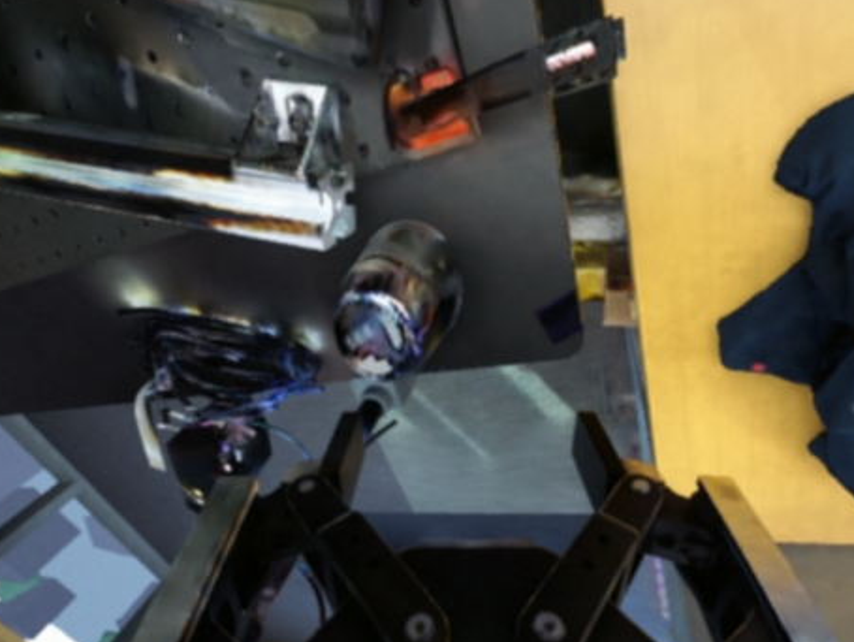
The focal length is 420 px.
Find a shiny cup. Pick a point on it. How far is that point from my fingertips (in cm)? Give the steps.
Where the fingertips would meet: pixel (467, 413), depth: about 18.2 cm
Shiny cup: pixel (422, 288), depth: about 22.8 cm
Ahead = object depth - fingertip depth = 22.8 - 18.2 = 4.6 cm
Right of the fingertips: about -2.3 cm
Down from the fingertips: about -6.1 cm
Straight-line distance = sqrt(ahead^2 + right^2 + down^2) = sqrt(4.6^2 + (-2.3)^2 + (-6.1)^2) = 8.0 cm
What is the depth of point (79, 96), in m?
0.253
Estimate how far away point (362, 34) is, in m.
0.177
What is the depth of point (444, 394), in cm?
141.2
